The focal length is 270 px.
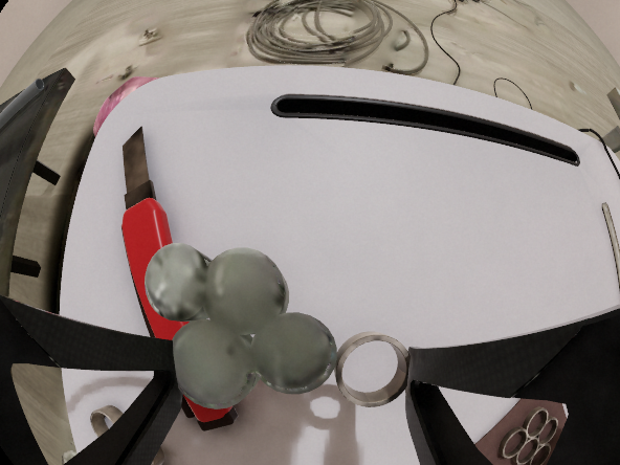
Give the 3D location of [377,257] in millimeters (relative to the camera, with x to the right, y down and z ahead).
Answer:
(36, 13, 138)

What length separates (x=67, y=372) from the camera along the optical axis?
0.117 meters

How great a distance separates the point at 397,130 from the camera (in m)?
0.158

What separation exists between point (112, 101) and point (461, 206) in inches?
25.86

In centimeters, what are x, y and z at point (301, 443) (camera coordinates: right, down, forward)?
(-0.6, 11.4, 11.2)

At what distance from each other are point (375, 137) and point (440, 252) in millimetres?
81

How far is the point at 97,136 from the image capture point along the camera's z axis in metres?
0.163

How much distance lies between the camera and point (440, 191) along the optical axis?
5.79 inches

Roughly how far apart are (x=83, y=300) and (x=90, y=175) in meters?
0.094

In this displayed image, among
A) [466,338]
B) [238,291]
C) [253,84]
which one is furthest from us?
[253,84]

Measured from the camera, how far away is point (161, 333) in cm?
11.3

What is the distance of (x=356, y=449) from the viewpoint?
0.110 metres

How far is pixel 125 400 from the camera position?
115 millimetres

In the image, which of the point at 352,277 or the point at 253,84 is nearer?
the point at 352,277

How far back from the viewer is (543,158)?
0.510 feet

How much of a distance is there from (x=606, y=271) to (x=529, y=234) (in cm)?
12.5

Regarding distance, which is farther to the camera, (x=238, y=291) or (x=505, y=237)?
(x=505, y=237)

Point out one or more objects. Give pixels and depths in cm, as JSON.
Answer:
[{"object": "saw blade", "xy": [611, 231], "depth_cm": 13.7}]
